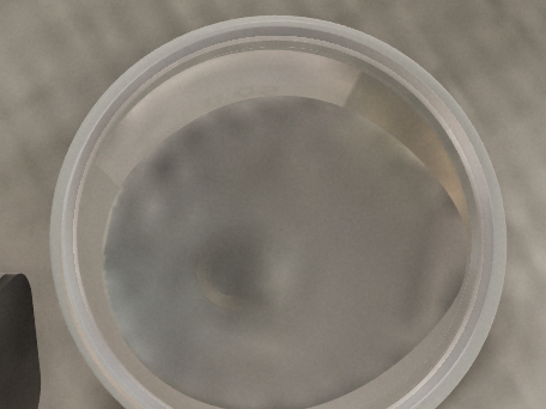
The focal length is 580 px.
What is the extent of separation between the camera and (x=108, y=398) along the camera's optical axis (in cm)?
10.5

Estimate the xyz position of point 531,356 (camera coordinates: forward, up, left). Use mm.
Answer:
(113, -29, -49)

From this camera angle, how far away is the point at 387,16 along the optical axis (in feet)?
0.407

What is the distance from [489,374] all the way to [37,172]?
0.096 metres

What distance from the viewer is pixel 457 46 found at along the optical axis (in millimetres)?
124

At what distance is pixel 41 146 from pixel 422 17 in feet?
0.272

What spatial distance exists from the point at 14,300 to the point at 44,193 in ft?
0.147

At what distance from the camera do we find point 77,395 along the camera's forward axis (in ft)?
0.344

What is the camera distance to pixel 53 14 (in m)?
0.119

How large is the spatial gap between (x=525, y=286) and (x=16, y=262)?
0.099 m

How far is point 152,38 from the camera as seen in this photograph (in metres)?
0.119

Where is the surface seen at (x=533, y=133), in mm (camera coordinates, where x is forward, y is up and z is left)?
(121, 14, -52)

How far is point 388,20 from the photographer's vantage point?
0.406 ft

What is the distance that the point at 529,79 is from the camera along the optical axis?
12.4 cm

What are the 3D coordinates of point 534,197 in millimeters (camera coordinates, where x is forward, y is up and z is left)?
(119, 1, -52)

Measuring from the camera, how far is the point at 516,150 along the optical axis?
4.74 inches
